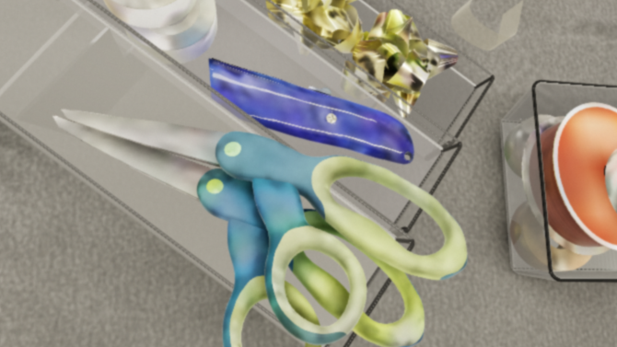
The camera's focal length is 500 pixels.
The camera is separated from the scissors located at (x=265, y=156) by twenty-three centimetres.
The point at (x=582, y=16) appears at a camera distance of forty-one centimetres.
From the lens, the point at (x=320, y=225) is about twenty-three centimetres away.
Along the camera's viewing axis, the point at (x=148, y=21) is twenty-eight centimetres out.
